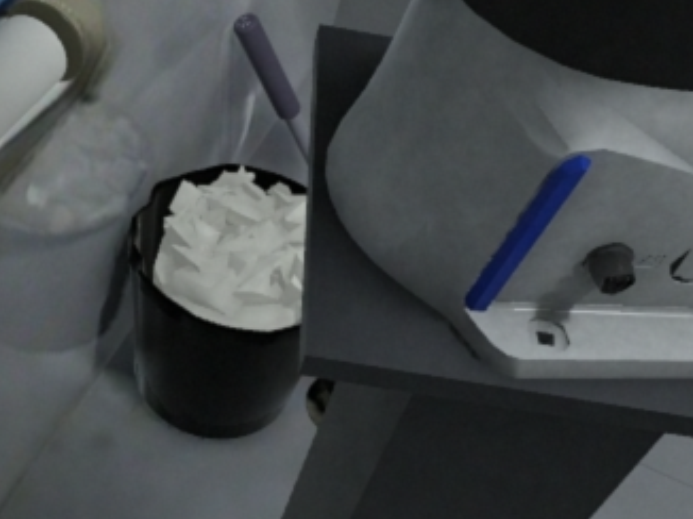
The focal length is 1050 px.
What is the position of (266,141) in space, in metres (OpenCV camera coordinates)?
(-0.132, -0.193, 1.727)

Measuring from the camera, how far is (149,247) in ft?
4.163

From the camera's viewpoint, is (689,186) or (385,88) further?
(385,88)

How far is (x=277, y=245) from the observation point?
1.223 metres

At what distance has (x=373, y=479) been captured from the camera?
1.683 feet

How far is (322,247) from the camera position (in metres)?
0.409

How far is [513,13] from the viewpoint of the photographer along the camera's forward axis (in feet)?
1.105

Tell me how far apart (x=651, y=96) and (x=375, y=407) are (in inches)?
9.32

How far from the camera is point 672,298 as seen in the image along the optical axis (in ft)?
1.345

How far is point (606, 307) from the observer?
40.7 centimetres

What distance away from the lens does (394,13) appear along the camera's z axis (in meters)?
1.846

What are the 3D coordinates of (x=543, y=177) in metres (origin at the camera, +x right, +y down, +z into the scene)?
(0.063, -0.026, 0.350)

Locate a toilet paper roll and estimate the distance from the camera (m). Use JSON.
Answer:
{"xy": [32, 67], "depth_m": 0.659}

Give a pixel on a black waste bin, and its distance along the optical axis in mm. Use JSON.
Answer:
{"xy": [228, 390], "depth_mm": 1215}

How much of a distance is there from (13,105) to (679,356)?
429 mm

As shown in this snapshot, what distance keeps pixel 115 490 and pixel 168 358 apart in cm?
18.5

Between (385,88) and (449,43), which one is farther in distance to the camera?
(385,88)

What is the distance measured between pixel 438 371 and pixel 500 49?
11.3 centimetres
